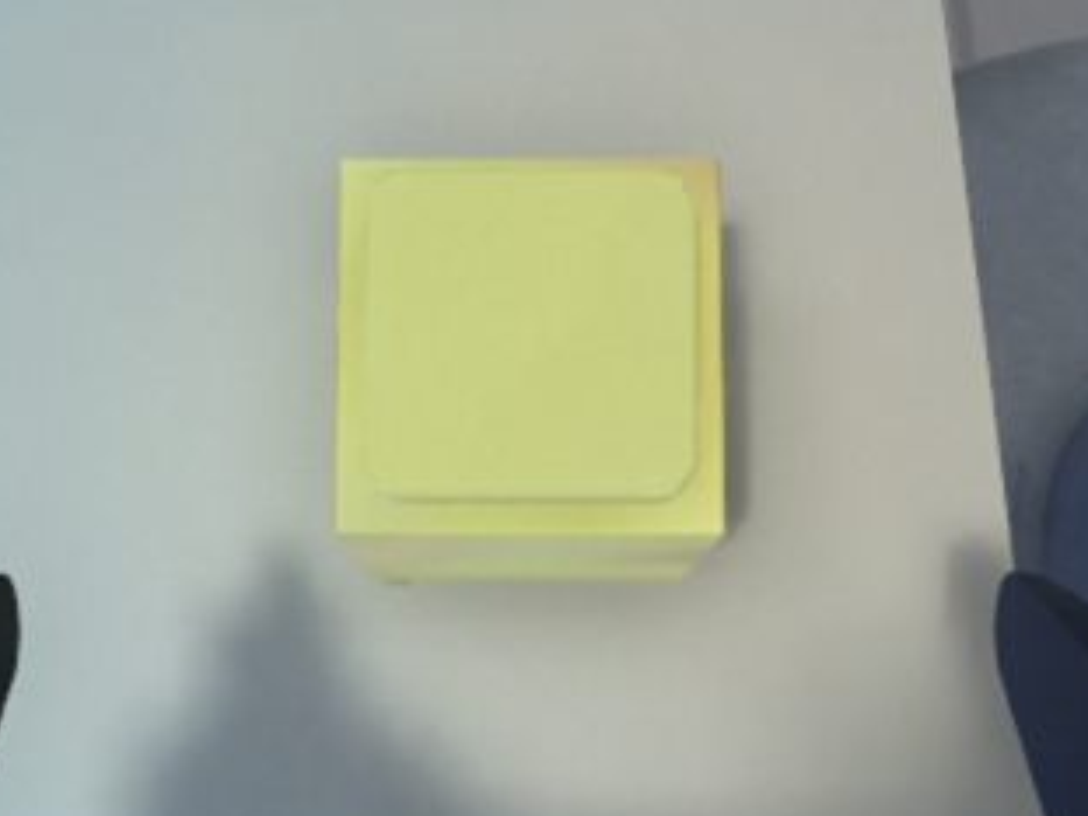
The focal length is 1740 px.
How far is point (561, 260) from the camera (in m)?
0.138
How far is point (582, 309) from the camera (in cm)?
13.8
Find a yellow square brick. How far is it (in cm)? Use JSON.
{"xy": [460, 278], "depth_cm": 13.8}
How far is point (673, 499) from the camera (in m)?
0.140
